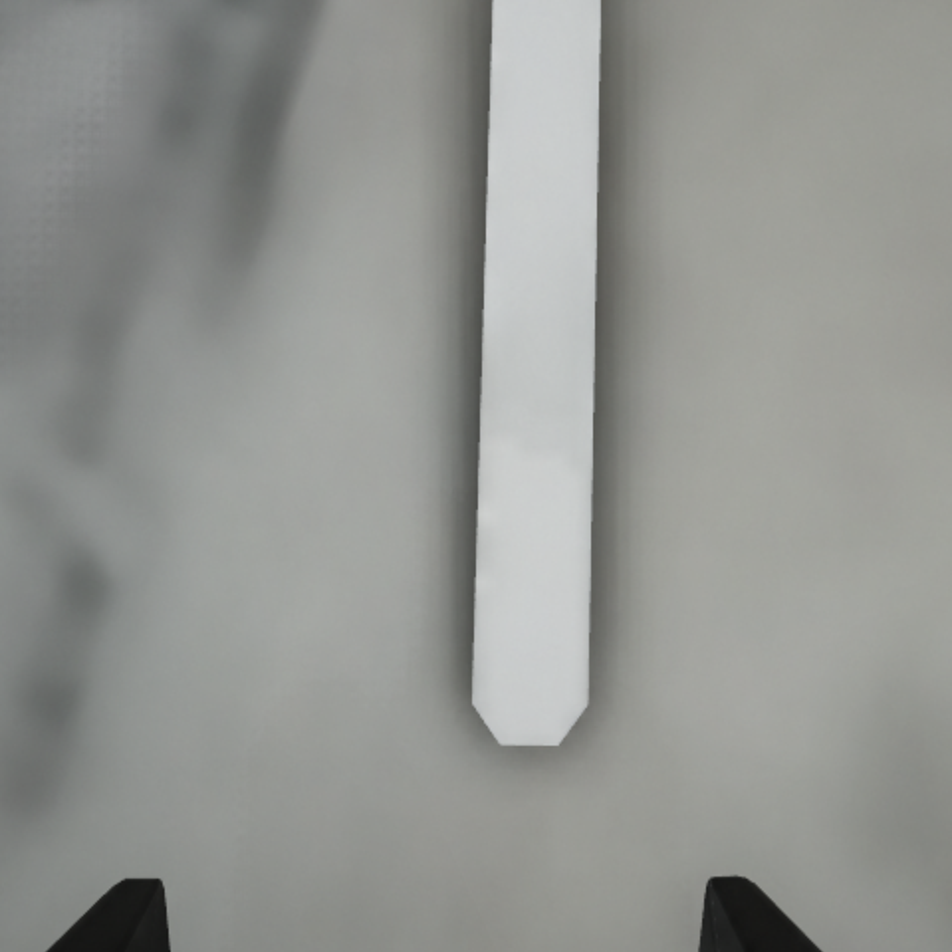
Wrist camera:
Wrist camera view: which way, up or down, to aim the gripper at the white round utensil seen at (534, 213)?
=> Looks like up.
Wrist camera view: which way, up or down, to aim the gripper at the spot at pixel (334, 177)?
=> Looks like up.
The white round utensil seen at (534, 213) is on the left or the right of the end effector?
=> Right.
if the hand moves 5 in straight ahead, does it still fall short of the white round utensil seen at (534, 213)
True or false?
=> false
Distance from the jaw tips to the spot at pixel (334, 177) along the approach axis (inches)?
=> 3.8 in ahead.
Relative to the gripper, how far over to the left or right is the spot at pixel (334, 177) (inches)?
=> For the spot at pixel (334, 177): 0.5 in to the left.
